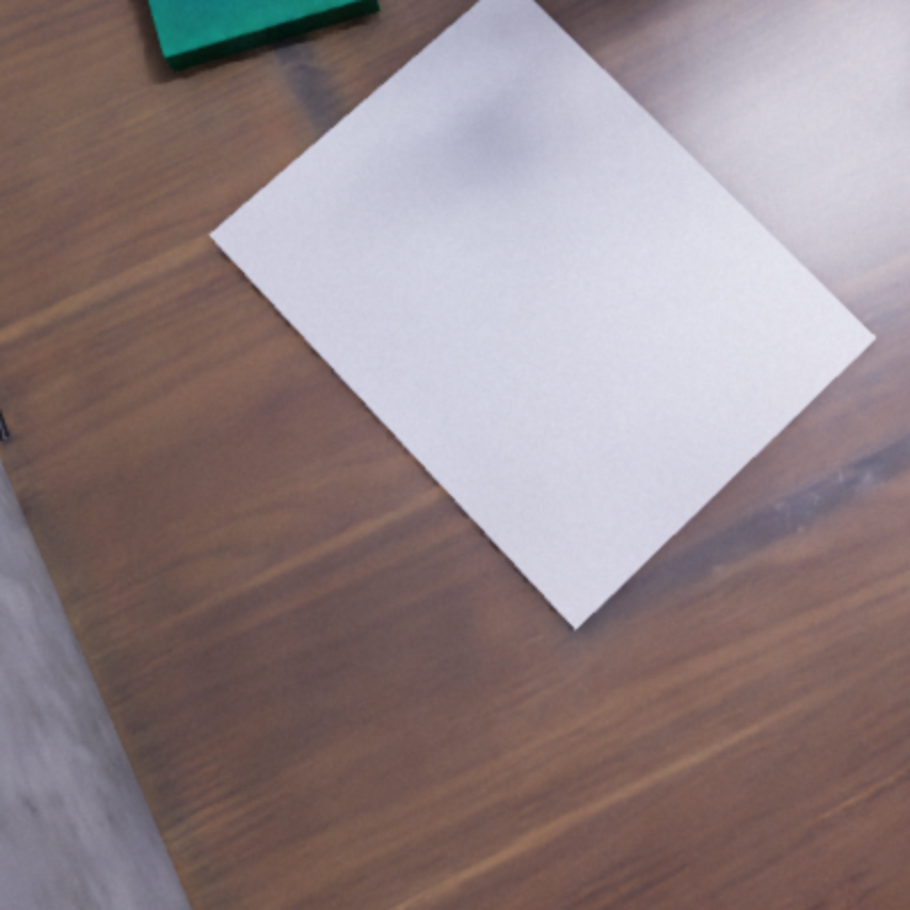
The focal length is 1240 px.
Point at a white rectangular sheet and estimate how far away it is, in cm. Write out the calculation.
Position in the image: (520, 298)
Edge pixels: (361, 104), (726, 484)
Size in pixels = √((726 - 361)² + (484 - 104)²) = 527 px
Actual size ≈ 27.9 cm
Depth = focal length × actual size / size in pixels = 1240 × 27.9 / 527 = 65.6 cm
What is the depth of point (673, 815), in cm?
60.0
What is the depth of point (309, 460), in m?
0.633
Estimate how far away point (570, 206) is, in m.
0.656
